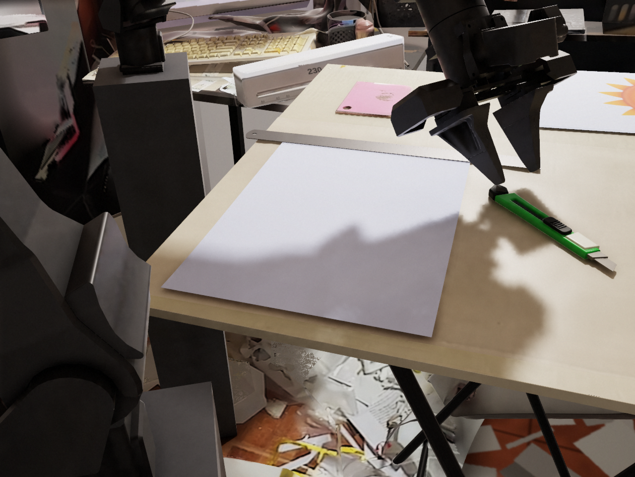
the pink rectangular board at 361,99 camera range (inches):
32.7
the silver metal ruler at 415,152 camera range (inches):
27.1
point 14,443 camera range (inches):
10.2
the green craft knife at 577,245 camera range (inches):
20.6
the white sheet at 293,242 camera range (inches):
21.5
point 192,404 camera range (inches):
15.7
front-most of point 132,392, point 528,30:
point 132,392
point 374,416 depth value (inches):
54.5
